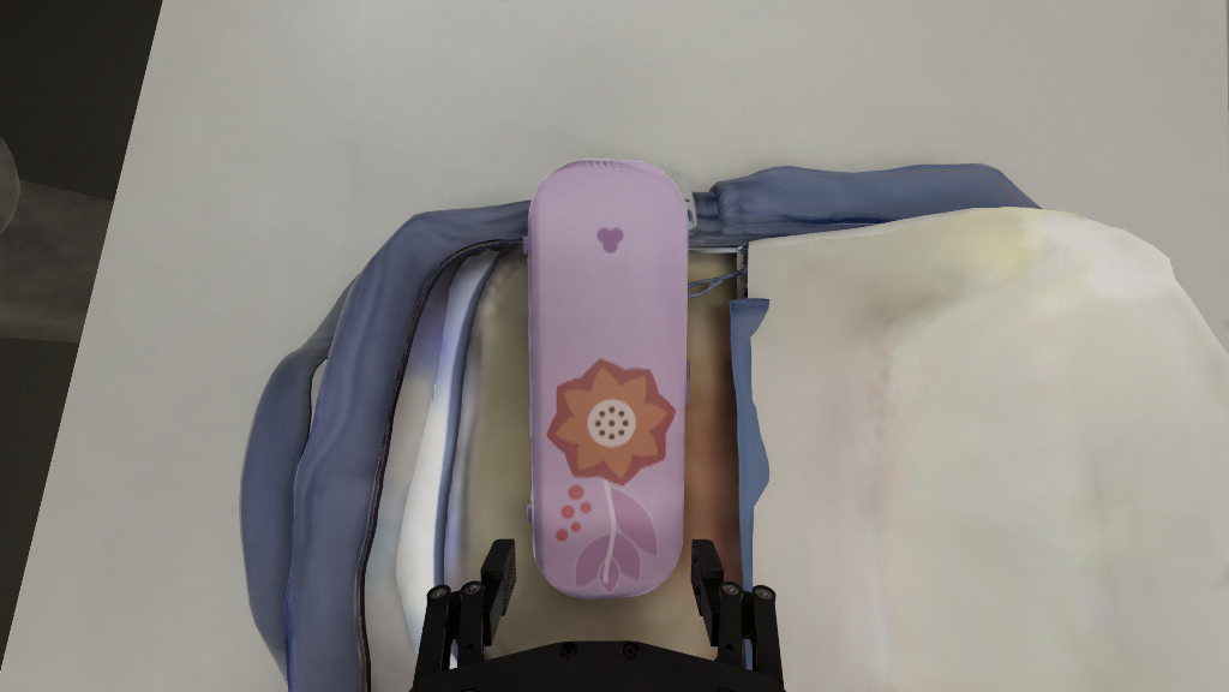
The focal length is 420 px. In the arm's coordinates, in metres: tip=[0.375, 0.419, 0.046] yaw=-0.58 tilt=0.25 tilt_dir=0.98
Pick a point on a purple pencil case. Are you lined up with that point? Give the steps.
Purple pencil case: pixel (624, 293)
Spot straight below the gripper: (605, 520)
Error right in the picture ≈ 0.010 m
Error up in the picture ≈ 0.112 m
Picture right, in the arm's axes = (cos(yaw), sin(yaw)) = (cos(-0.58), sin(-0.58)) = (0.836, -0.548)
Picture up, in the arm's axes = (-sin(yaw), cos(yaw)) = (0.548, 0.836)
Move = error right · picture right + error up · picture up = 0.010 · (0.836, -0.548) + 0.112 · (0.548, 0.836) = (0.070, 0.088) m
New position = tip + move = (0.375, 0.419) + (0.070, 0.088) = (0.445, 0.507) m
Length of the move = √(0.070² + 0.088²) = 0.112 m
Lined up (within 0.02 m)? 0.112 ≥ 0.02, so no
